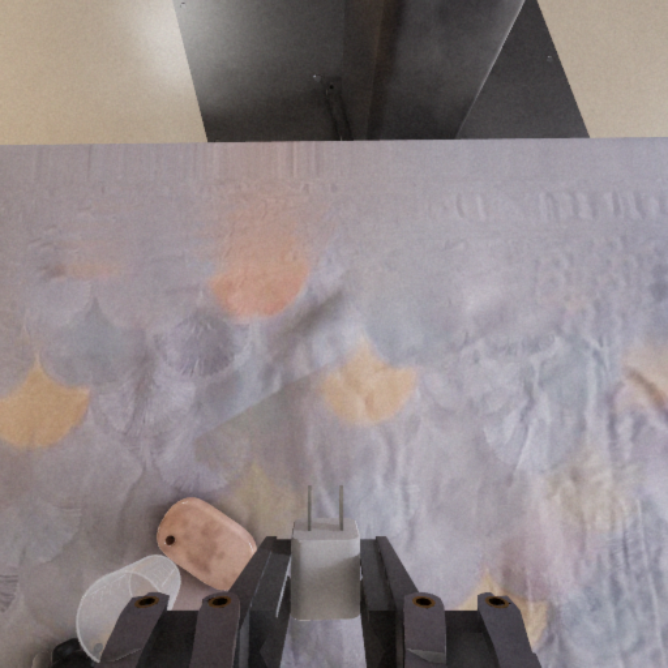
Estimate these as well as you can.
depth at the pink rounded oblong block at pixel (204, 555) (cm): 22
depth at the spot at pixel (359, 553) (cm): 16
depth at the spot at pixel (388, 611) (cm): 12
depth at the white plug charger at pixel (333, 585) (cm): 15
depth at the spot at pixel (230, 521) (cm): 23
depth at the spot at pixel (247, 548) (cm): 23
